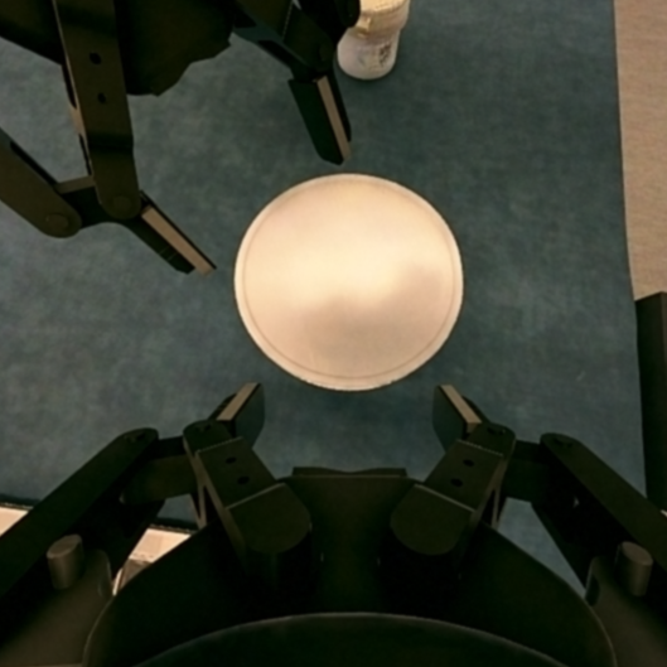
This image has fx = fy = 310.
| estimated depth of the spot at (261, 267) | 0.14 m. |
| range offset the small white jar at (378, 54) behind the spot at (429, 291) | 0.10 m. |
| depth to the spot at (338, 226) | 0.14 m. |
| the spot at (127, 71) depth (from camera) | 0.09 m. |
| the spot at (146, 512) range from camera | 0.10 m. |
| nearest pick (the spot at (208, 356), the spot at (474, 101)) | The spot at (208, 356). |
